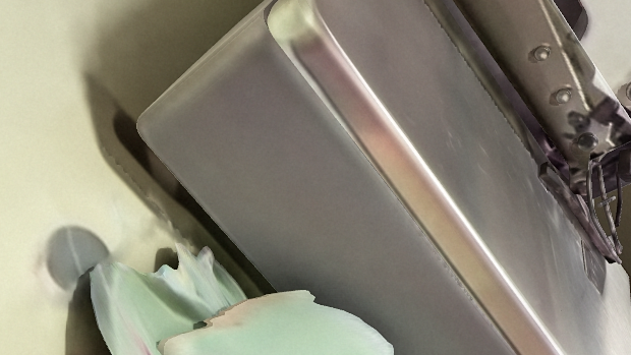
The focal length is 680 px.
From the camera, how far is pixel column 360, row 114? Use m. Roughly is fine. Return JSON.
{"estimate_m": 0.21}
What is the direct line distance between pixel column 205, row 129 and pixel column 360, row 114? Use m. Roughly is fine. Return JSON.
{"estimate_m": 0.06}
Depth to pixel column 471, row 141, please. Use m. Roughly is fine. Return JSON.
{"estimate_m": 0.26}
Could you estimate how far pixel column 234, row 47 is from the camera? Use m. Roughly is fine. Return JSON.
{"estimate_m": 0.22}
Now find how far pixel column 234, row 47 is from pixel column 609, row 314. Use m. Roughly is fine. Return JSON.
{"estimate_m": 0.20}
